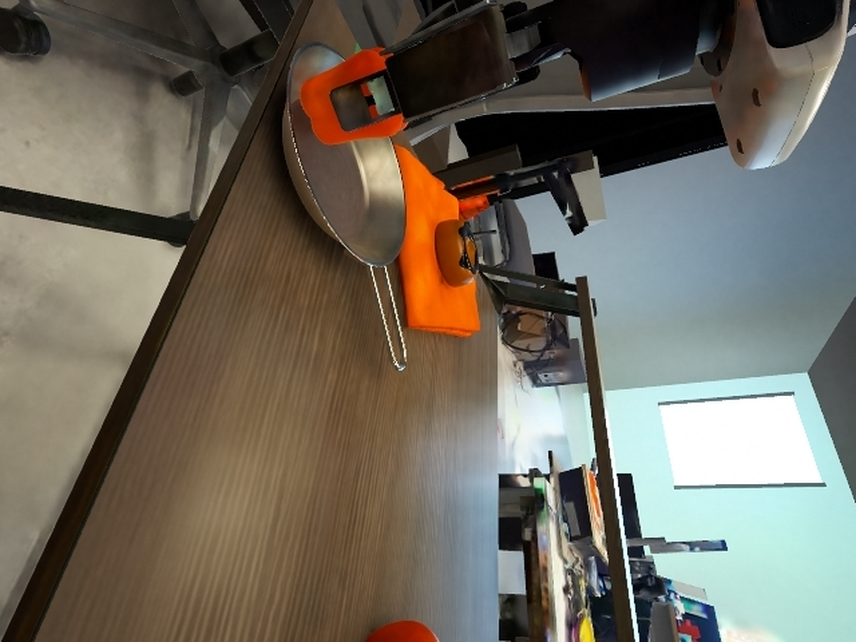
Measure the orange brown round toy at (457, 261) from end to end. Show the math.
Actual size ≈ 6.1 cm
Edges: (449, 219), (463, 286)
Apparent size = sqrt((463 - 449)^2 + (286 - 219)^2) = 68 px
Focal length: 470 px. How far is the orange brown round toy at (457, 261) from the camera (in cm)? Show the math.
Distance = focal length * actual size / apparent size = 470 * 6.1 / 68 = 42.2 cm
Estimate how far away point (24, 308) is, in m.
0.731
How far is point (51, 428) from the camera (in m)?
0.745
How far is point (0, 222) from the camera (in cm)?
71.6
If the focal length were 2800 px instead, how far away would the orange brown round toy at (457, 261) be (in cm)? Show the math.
Distance = focal length * actual size / apparent size = 2800 * 6.1 / 68 = 251.2 cm
